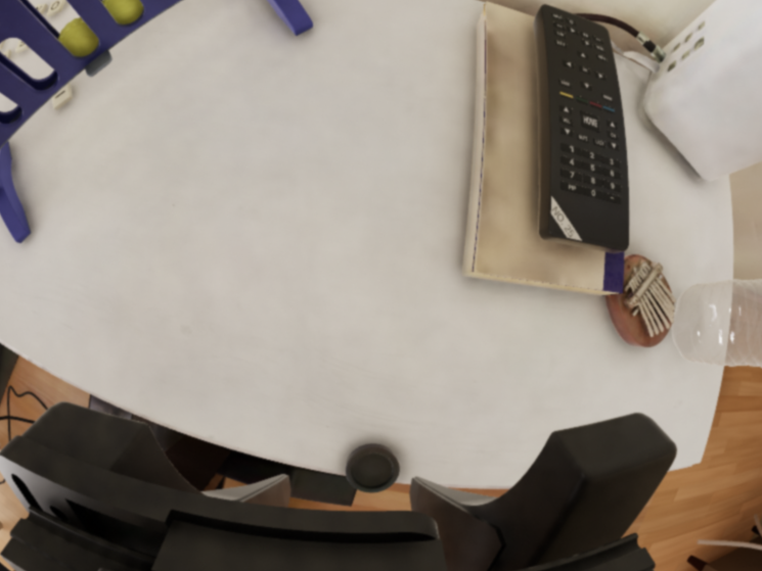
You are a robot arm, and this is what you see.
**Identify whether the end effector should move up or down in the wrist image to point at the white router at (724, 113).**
up

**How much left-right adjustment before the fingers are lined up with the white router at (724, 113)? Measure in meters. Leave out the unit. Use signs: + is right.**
0.264

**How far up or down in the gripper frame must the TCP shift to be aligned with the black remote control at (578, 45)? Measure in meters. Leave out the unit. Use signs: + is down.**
-0.205

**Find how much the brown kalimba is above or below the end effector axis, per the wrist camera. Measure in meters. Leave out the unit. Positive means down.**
-0.031

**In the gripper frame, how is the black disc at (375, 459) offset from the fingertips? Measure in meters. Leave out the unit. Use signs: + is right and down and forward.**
[0.014, 0.041, 0.053]

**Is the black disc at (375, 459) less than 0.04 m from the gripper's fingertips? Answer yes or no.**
no

